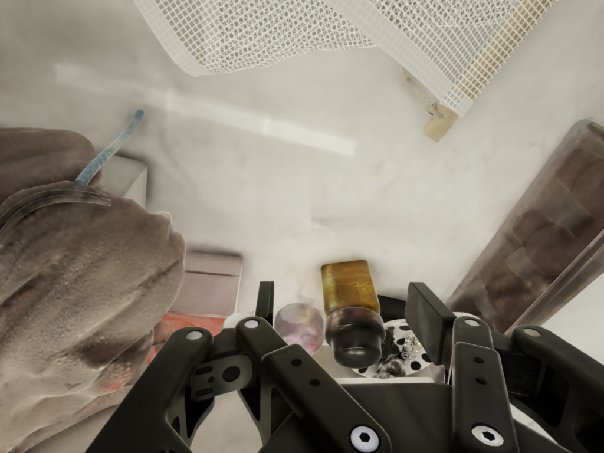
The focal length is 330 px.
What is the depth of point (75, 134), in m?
0.16
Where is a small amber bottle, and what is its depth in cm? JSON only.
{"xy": [351, 292], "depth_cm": 26.1}
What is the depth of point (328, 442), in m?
0.07
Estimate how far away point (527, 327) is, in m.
0.12
